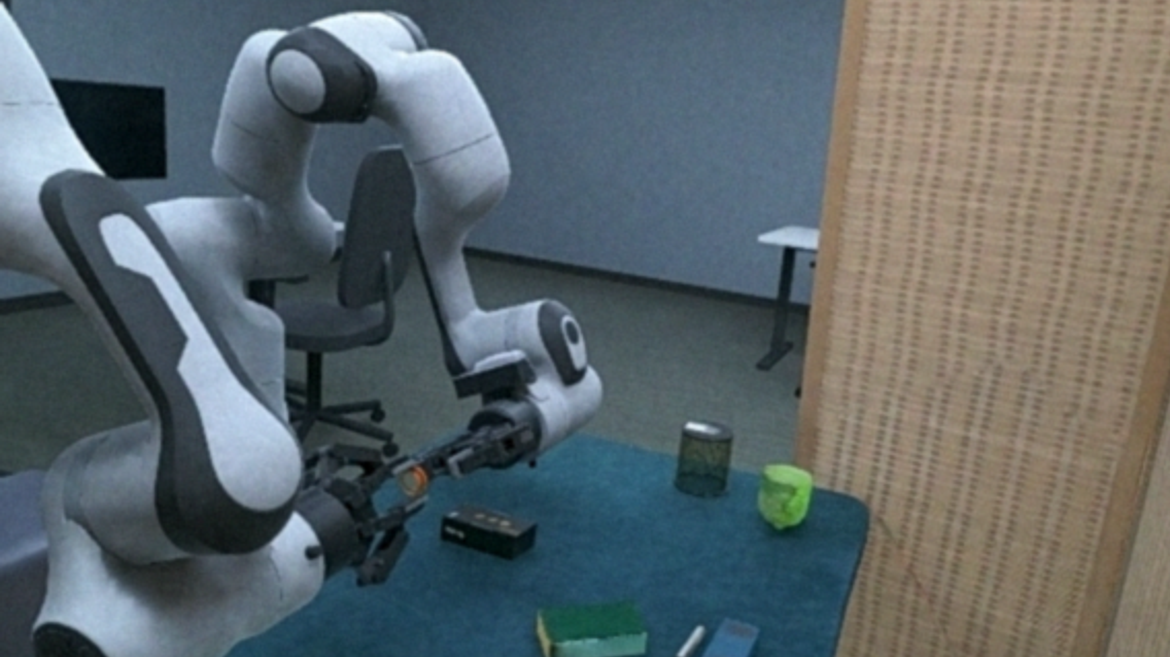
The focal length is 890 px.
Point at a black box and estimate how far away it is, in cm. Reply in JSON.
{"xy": [520, 532], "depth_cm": 111.9}
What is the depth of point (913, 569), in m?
1.411
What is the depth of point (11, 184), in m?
0.524
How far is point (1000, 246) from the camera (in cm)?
127.7
